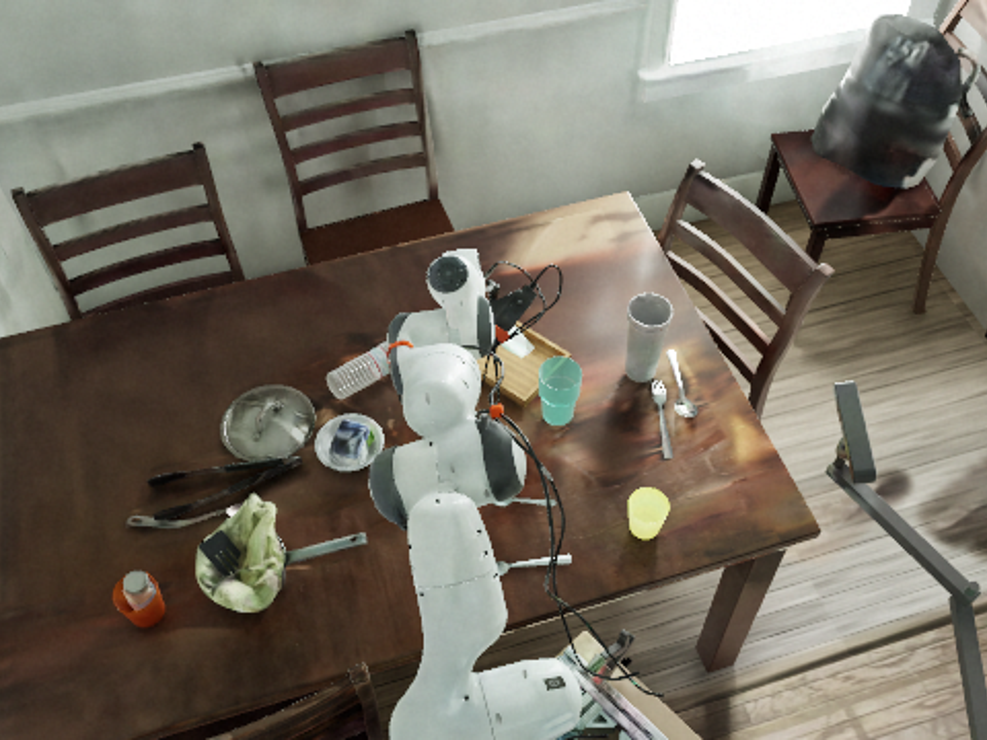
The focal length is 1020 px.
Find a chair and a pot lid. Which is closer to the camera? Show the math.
Chair: at (360, 227), depth ≈ 287.7 cm
Pot lid: at (268, 418), depth ≈ 211.1 cm
Comparison: 211.1 < 287.7
Closer to the camera: pot lid
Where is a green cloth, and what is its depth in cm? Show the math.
Pixel: (253, 539)
Opposite edges: (210, 598), (276, 532)
Size in pixels = √((276 - 210)² + (598 - 532)²) = 93 px
Physical size ≈ 16.0 cm
Distance = focal length × physical size / size in pixels = 1020 × 16.0 / 93 = 175.5 cm
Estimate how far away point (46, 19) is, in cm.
234.9
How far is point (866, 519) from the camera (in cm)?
284.6
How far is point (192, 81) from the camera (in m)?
2.560
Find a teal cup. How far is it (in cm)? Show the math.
Pixel: (564, 383)
Opposite edges: (560, 356), (560, 425)
Size in pixels = 425 - 356 = 69 px
Physical size ≈ 14.7 cm
Distance = focal length × physical size / size in pixels = 1020 × 14.7 / 69 = 217.3 cm
